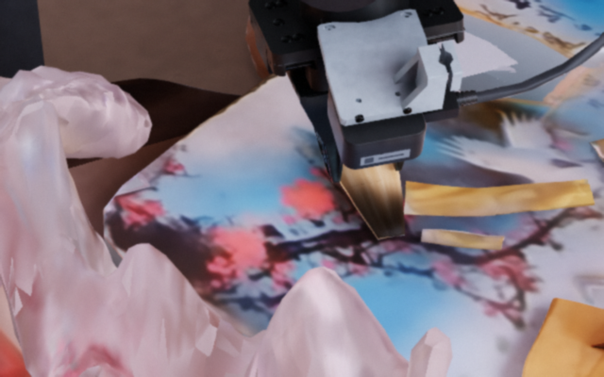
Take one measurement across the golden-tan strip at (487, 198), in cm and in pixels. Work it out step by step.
True size: about 10.3 cm
Edge pixels: (404, 199), (592, 197)
Apparent size = sqrt((592 - 404)^2 + (199 - 197)^2) = 188 px
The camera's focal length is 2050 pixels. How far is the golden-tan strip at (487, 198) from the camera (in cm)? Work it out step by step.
Distance = focal length * true size / apparent size = 2050 * 10.3 / 188 = 112.3 cm
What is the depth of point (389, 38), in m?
1.02
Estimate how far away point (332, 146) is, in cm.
109.2
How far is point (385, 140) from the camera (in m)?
1.00
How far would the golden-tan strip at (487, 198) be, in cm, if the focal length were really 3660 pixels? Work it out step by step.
Distance = focal length * true size / apparent size = 3660 * 10.3 / 188 = 200.5 cm
